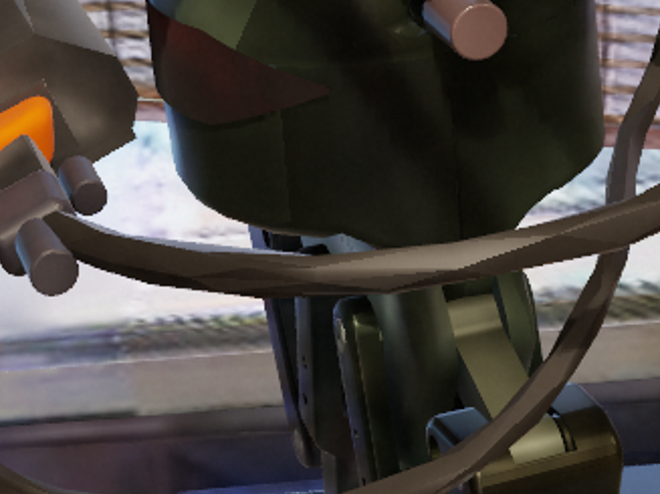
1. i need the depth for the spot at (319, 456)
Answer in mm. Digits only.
567
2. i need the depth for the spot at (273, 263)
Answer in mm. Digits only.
342
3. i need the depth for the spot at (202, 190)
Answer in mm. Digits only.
484
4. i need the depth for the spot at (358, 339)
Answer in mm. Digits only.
494
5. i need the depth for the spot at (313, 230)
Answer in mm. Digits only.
473
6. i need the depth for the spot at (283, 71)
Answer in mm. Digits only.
460
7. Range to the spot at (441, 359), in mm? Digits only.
474
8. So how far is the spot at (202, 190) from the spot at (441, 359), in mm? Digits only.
50
